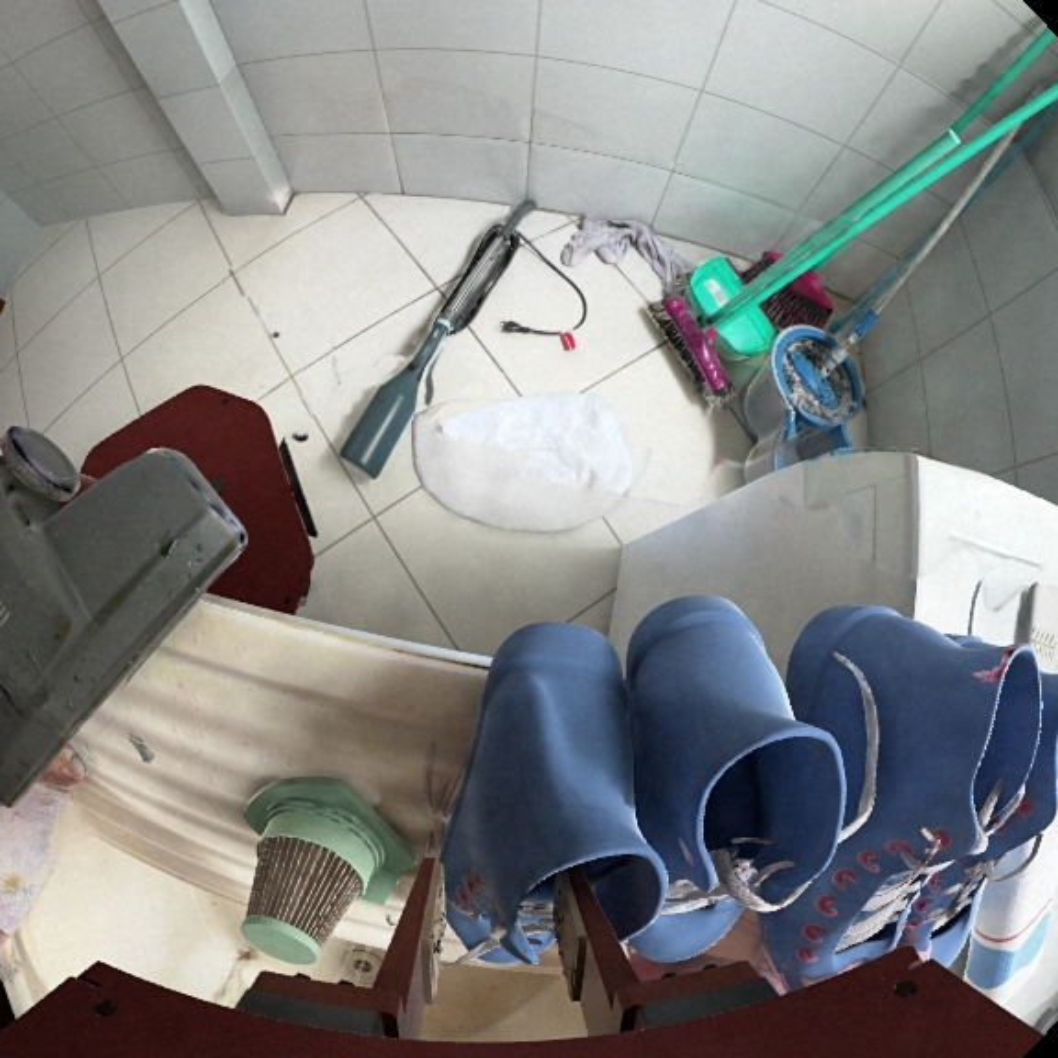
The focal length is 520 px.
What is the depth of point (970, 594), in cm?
23.4
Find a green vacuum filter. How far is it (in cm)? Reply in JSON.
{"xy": [333, 827], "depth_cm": 23.3}
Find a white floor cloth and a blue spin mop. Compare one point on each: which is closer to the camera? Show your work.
White floor cloth: pixel (474, 458), depth ≈ 109.7 cm
Blue spin mop: pixel (825, 377), depth ≈ 97.1 cm
Comparison: 97.1 < 109.7
Answer: blue spin mop
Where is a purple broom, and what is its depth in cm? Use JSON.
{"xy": [697, 360], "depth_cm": 108.9}
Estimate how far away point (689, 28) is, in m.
0.582
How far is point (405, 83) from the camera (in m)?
0.842
